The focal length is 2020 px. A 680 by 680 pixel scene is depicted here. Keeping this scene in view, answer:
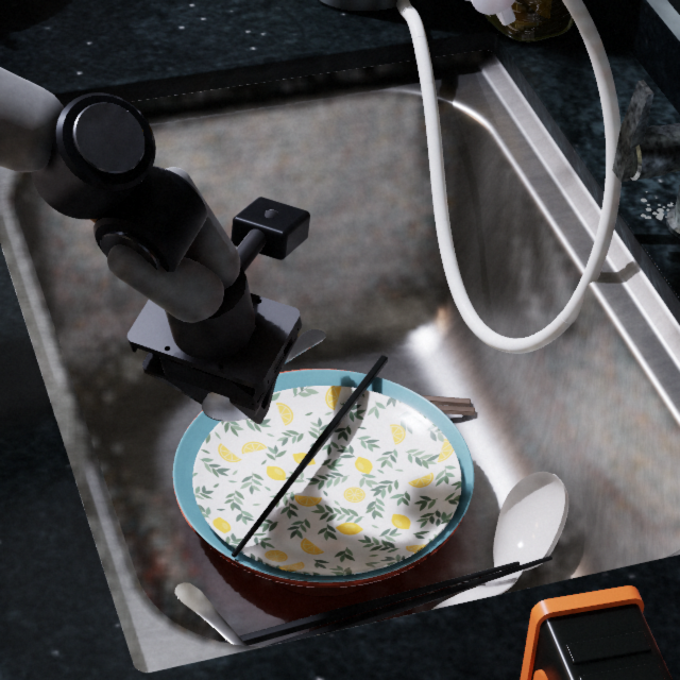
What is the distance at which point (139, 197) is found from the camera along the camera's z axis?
1.254m

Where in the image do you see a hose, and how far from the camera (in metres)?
(526, 345), 1.475 metres

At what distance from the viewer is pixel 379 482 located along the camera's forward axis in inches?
59.19

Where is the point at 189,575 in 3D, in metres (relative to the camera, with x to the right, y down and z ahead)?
(-0.109, 0.170, 1.464)

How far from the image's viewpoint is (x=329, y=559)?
56.69 inches

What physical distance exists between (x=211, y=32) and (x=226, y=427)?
0.308 meters

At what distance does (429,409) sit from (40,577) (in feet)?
1.592

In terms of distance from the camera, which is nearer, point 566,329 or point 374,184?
point 566,329

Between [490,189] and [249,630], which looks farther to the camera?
[490,189]

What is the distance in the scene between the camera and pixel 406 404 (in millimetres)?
1564

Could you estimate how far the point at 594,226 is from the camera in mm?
1446

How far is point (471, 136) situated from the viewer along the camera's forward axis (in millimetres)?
1567

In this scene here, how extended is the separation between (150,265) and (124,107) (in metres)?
0.099

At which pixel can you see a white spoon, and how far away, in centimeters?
[533,495], 148.8 centimeters

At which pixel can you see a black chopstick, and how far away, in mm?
(253, 640), 1402 mm

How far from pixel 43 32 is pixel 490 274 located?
1.294 feet

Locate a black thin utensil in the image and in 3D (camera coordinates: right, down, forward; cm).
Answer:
(396, 607), at (4.0, 18.8, 142.1)

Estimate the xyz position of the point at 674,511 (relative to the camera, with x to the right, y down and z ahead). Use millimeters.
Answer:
(219, 113, 1327)

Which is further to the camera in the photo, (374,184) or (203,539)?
(374,184)

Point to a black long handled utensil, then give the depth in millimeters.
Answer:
[341, 412], 1535 millimeters

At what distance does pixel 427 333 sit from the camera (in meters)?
1.662

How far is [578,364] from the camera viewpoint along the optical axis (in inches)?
56.78

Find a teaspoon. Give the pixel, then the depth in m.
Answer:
(188, 597), 1.424 m
